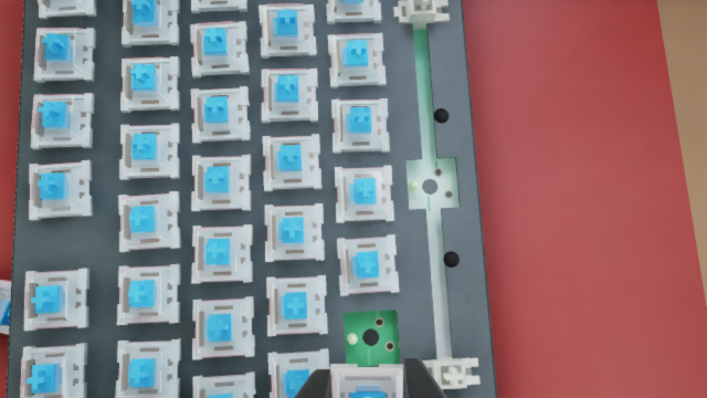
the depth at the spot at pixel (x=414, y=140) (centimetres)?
16.1 cm.

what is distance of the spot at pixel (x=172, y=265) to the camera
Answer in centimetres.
15.1 cm.

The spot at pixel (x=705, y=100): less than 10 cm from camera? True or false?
False.

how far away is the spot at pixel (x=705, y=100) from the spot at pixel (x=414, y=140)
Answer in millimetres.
95 mm.

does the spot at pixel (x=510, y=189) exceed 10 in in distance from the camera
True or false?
False.

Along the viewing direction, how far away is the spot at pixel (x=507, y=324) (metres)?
0.169 m.

